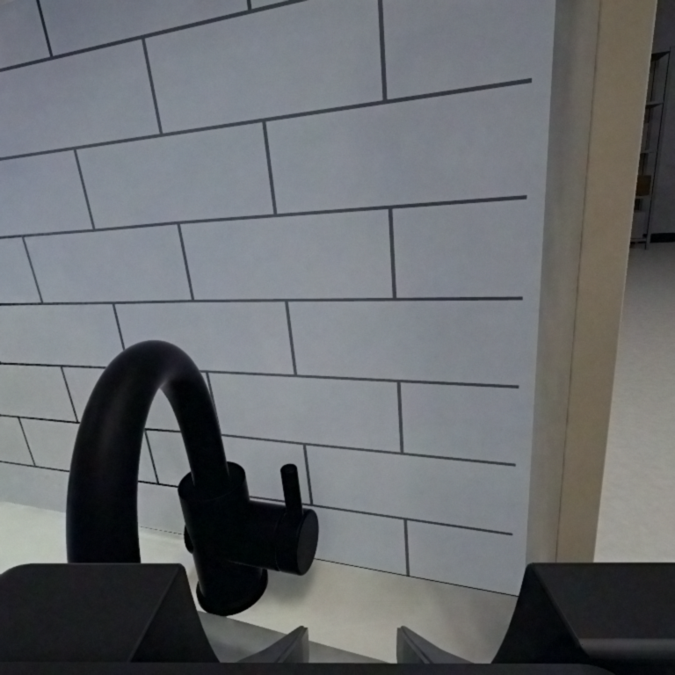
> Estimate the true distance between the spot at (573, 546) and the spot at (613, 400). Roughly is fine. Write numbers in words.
one hundred ninety-four centimetres
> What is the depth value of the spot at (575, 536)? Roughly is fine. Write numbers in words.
twelve centimetres
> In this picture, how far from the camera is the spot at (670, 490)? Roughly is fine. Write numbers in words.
one hundred twenty-six centimetres
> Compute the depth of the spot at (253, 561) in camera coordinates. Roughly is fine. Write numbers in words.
twenty-one centimetres
